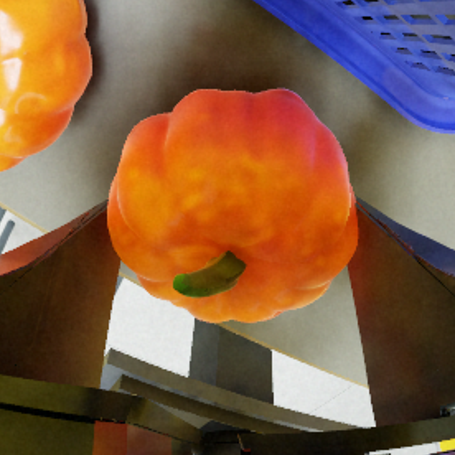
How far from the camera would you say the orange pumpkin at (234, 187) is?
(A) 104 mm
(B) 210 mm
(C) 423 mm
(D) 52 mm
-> A
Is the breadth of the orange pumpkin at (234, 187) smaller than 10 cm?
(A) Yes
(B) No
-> A
